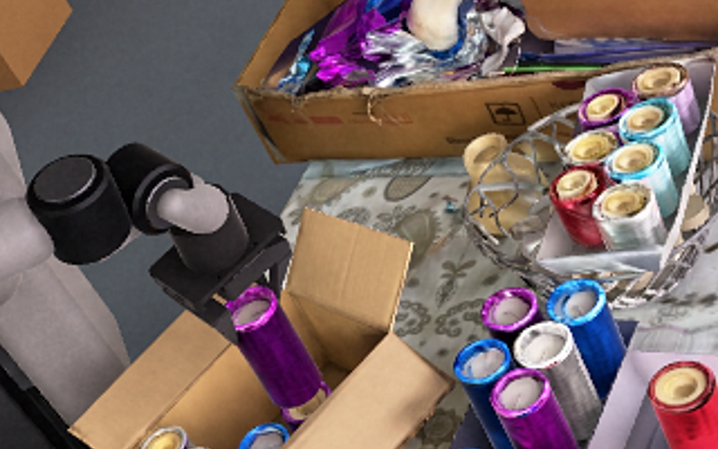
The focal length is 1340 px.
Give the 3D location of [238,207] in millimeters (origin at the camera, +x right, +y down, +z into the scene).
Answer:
(-99, -14, 1108)

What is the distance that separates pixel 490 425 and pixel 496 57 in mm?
486

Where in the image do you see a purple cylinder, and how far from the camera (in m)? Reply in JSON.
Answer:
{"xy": [268, 346], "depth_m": 1.139}

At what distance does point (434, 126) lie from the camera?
1561 millimetres

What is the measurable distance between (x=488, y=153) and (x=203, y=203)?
523 millimetres

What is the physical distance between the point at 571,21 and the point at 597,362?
43.6cm

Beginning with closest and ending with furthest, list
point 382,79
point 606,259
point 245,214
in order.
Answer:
point 245,214 → point 606,259 → point 382,79

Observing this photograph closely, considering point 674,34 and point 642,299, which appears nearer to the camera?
point 642,299

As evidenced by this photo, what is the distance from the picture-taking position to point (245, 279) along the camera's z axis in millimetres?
1080

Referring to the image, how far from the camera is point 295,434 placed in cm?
119.5

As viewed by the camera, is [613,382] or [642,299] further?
[642,299]

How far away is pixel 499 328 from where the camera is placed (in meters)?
1.219

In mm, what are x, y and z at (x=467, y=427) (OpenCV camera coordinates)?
(100, 188, 1255)

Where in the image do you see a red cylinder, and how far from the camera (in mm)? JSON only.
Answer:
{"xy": [698, 441], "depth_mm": 1100}

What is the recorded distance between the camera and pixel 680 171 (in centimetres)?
128.5

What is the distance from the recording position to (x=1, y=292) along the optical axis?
121.6 centimetres

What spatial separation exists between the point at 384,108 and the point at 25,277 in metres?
0.459

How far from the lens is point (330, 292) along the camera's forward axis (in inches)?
51.52

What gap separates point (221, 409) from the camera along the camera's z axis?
4.378ft
